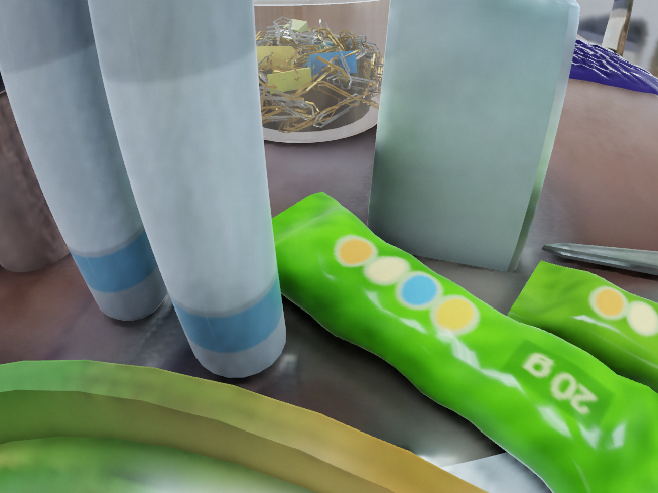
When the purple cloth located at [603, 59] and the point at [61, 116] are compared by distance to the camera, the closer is the point at [61, 116].
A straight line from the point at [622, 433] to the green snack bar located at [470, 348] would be 41 mm long.
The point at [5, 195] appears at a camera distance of 117 mm.
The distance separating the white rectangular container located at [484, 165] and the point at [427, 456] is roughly 80 mm.
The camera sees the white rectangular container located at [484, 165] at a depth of 117 mm.
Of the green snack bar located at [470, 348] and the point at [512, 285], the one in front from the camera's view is the green snack bar located at [470, 348].
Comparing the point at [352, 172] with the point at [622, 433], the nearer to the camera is the point at [622, 433].
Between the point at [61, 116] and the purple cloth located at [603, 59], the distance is 440 mm.
